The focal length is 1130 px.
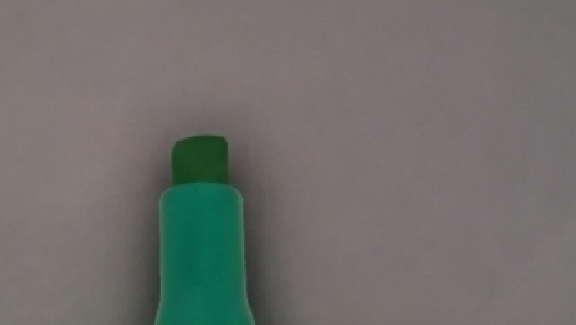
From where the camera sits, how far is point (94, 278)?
11.2 cm

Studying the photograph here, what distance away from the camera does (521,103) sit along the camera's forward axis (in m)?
0.122

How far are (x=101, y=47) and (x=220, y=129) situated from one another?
0.016 m

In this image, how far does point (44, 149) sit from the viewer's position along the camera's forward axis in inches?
4.61

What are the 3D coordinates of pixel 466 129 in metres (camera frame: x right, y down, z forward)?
(0.019, -0.003, 0.121)

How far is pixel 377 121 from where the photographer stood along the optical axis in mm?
120

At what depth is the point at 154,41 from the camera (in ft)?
0.402

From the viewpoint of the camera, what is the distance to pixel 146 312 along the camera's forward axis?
0.111 meters

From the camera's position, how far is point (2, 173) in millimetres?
116

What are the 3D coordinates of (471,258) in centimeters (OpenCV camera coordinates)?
(1.9, 1.0, 11.5)

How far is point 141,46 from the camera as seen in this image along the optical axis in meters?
0.122

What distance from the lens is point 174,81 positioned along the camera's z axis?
0.396 feet

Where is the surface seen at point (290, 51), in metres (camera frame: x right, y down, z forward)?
(0.000, -0.012, 0.123)
